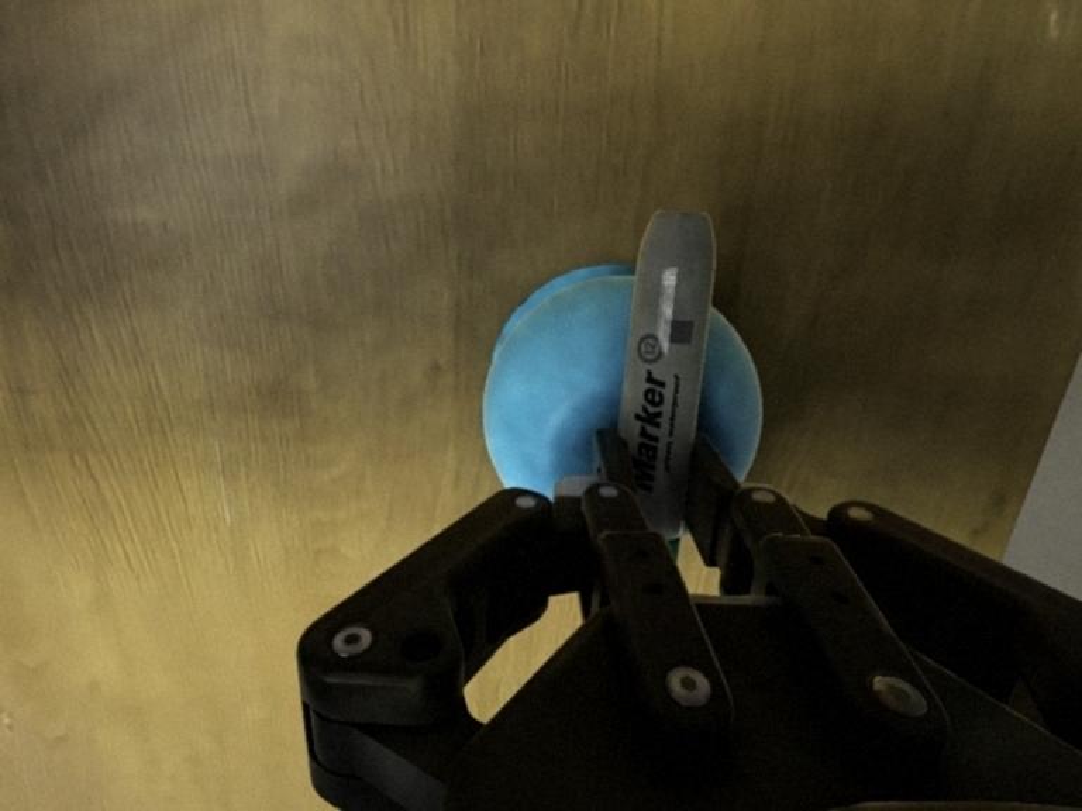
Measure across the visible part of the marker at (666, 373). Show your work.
True size ~ 2.0 cm
Edge pixels: (624, 369), (701, 378)
Apparent size = sqrt((701 - 624)**2 + (378 - 369)**2) = 78 px
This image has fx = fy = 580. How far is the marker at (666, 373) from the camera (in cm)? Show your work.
Distance = focal length * true size / apparent size = 580 * 2.0 / 78 = 14.9 cm
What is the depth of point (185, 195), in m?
0.222
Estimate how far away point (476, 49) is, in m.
0.205
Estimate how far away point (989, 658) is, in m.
0.109
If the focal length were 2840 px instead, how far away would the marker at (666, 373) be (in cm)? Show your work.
Distance = focal length * true size / apparent size = 2840 * 2.0 / 78 = 72.8 cm
